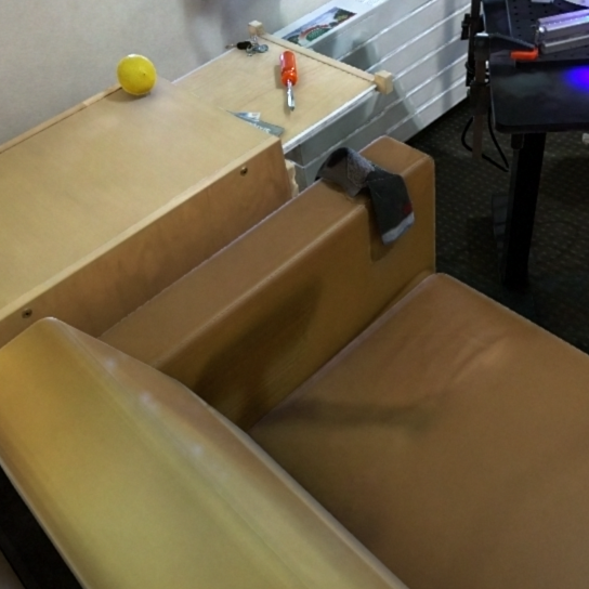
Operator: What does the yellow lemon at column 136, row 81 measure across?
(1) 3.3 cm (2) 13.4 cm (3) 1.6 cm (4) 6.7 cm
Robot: 4
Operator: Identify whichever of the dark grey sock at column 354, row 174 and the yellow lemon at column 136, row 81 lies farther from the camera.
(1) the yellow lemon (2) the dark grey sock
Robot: 1
